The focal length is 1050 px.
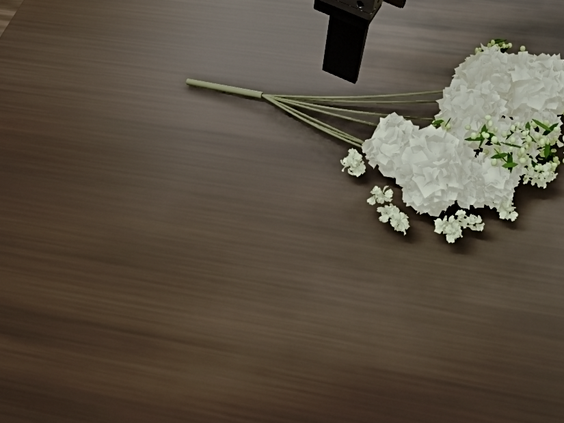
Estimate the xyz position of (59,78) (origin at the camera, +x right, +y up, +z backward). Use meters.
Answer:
(-0.199, 0.118, -0.931)

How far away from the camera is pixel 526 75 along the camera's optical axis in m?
0.790

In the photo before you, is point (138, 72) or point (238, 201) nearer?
point (238, 201)

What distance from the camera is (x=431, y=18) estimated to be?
942 millimetres

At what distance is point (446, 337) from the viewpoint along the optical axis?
2.387 ft

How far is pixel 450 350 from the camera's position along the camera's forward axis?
2.366 ft

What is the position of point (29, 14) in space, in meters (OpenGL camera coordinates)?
(-0.240, 0.187, -0.992)

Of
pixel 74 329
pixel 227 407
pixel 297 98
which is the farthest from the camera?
pixel 297 98

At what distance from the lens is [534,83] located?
78.6cm

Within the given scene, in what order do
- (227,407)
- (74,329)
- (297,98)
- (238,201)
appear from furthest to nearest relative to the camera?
1. (297,98)
2. (238,201)
3. (74,329)
4. (227,407)

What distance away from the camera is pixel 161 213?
2.693 feet

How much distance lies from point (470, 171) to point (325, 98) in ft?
0.540

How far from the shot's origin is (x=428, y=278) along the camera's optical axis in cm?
76.1

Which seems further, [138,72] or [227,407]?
[138,72]

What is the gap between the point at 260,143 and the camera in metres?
0.860

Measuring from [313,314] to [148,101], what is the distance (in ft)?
0.877

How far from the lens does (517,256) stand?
2.516 feet

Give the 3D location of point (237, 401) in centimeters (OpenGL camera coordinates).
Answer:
(-3.0, -12.9, -70.9)

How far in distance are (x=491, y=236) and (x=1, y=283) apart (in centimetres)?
37.0

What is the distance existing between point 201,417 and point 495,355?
0.205 metres

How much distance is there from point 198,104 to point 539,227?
305 millimetres

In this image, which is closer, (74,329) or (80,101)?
(74,329)

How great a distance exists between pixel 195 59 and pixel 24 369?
0.331m
